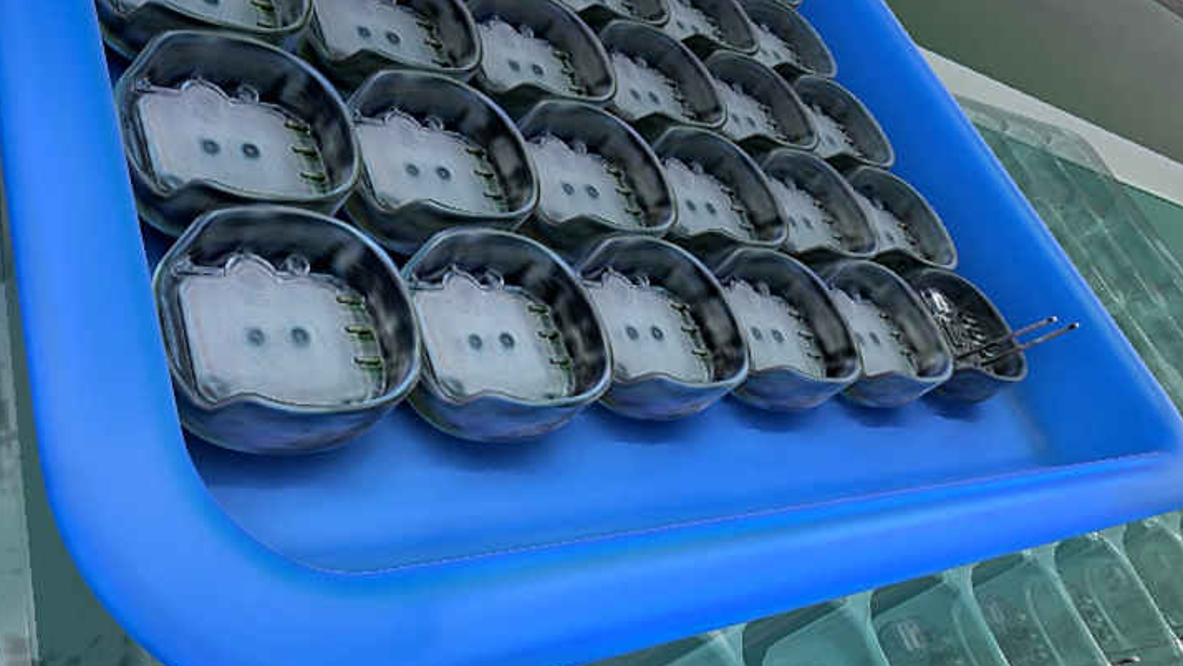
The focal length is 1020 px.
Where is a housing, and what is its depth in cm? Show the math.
Position in the image: (285, 343)
Opposite edges: (266, 203), (315, 452)
Span in pixels = √((315 - 266)² + (452 - 203)²) = 254 px
Physical span ≈ 2.7 cm
Depth = focal length · physical span / span in pixels = 1020 · 2.7 / 254 = 10.8 cm
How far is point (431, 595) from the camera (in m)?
0.080
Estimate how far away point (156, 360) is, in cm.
7.8
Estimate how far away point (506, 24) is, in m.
0.175
